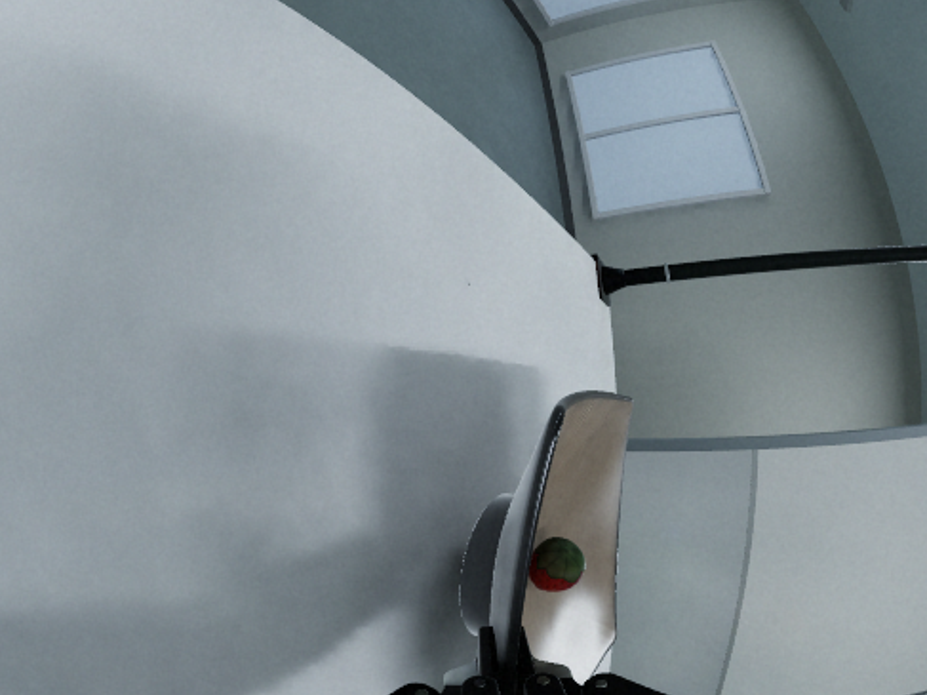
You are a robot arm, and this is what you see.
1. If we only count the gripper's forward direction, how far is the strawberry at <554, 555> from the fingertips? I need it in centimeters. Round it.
6
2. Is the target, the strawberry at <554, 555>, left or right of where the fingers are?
right
